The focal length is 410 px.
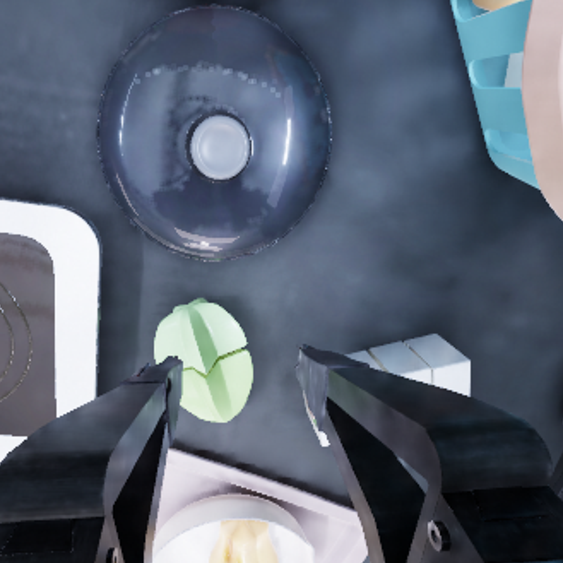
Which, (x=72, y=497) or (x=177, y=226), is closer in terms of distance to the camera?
(x=72, y=497)

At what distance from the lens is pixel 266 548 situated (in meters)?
0.277

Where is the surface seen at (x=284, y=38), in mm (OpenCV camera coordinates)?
(-3, -106, 196)

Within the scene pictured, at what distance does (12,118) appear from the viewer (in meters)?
0.185

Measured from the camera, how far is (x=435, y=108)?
232 mm

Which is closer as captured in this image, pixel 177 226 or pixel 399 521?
pixel 399 521

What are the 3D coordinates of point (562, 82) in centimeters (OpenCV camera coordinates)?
(6.1, -4.3, 10.9)

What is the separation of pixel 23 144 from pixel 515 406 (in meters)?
0.350

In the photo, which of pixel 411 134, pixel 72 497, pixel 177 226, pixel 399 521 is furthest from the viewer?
pixel 411 134

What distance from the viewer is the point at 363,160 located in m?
0.231

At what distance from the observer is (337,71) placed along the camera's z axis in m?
0.215

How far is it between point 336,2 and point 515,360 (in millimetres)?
240

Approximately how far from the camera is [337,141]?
0.225 m

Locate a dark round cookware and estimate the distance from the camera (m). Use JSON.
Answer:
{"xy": [182, 146], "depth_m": 0.193}

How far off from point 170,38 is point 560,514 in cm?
20.4

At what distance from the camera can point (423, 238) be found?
253mm

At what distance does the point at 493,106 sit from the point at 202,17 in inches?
5.36

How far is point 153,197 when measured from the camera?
0.198 m
